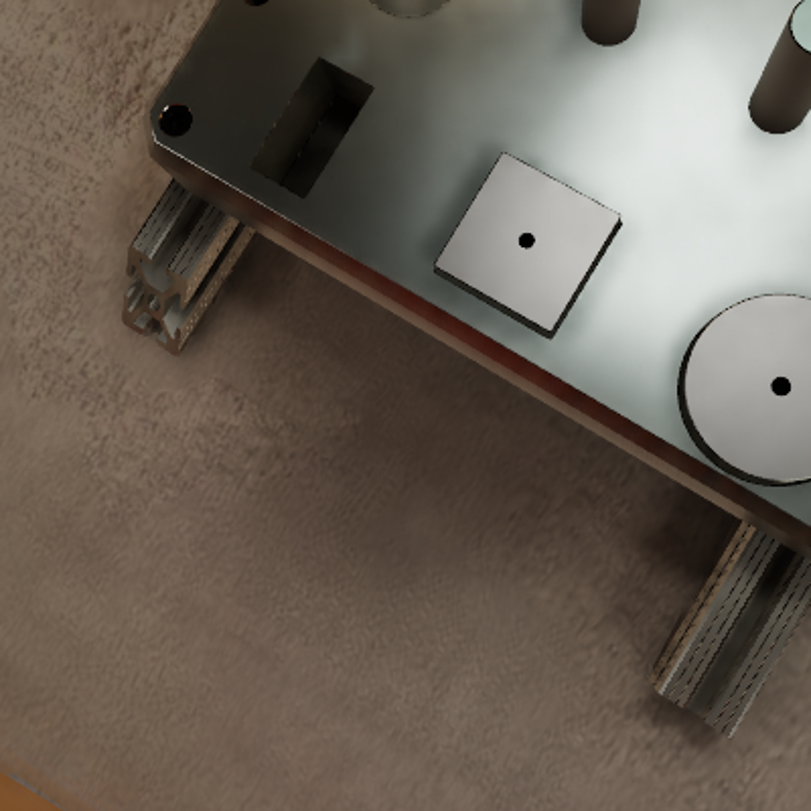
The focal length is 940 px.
### Estimate the distance that separates the silver square metal block at pixel (x=542, y=272) and the silver round metal block at pixel (x=749, y=402).
The real-world distance between the silver square metal block at pixel (x=542, y=272) and the silver round metal block at pixel (x=749, y=402) is approximately 0.065 meters.

### How far off is the silver square metal block at pixel (x=542, y=272) from whoever took this picture?
The silver square metal block at pixel (x=542, y=272) is at a depth of 0.257 meters.

### What's the grasp width for the silver square metal block at pixel (x=542, y=272)?
The breadth of the silver square metal block at pixel (x=542, y=272) is about 0.038 meters.

